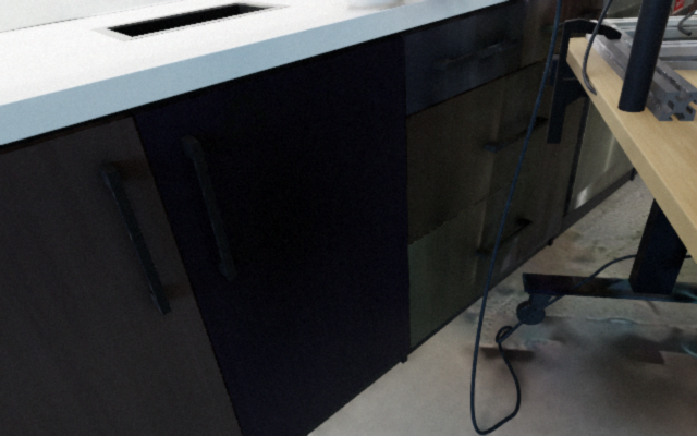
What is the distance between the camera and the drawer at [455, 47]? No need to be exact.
35 inches

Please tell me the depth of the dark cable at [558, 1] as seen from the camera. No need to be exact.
33 inches

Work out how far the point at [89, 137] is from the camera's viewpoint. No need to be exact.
21 inches

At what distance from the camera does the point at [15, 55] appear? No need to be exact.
27 inches

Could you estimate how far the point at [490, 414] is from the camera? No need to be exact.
44 inches

